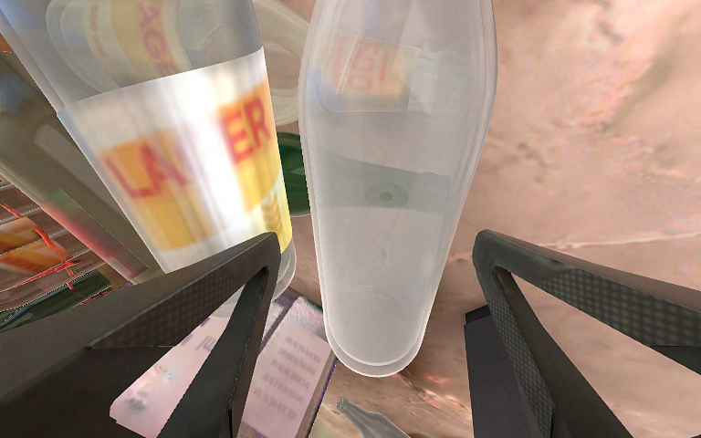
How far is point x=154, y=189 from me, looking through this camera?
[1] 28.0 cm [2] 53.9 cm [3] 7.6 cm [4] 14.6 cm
3
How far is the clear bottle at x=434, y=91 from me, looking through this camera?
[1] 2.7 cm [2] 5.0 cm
2
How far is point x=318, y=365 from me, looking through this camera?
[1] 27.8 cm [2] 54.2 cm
1
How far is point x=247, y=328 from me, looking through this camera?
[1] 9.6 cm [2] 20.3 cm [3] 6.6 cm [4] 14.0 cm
3
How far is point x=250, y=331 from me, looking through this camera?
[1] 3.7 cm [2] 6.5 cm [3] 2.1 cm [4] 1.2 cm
2
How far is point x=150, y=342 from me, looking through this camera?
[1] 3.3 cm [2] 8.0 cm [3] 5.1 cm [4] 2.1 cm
1
